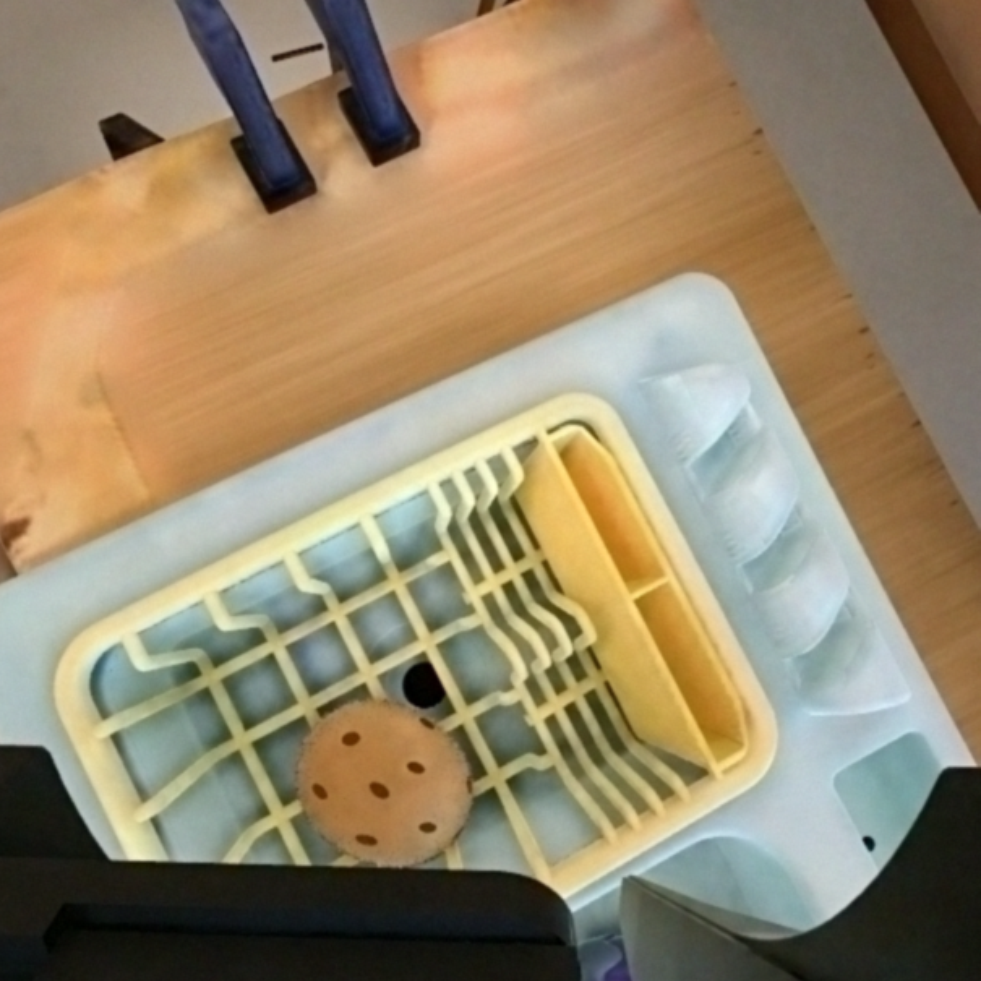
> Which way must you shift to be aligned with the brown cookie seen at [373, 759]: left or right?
Left.
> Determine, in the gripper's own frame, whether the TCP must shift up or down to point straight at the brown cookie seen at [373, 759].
Down.
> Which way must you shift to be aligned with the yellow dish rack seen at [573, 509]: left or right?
Right.
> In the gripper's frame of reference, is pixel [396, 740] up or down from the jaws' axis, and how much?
1.5 centimetres down.
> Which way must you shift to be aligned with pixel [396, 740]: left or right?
Left.
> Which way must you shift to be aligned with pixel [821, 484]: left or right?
Right.
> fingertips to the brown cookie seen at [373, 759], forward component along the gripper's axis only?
6.2 centimetres.
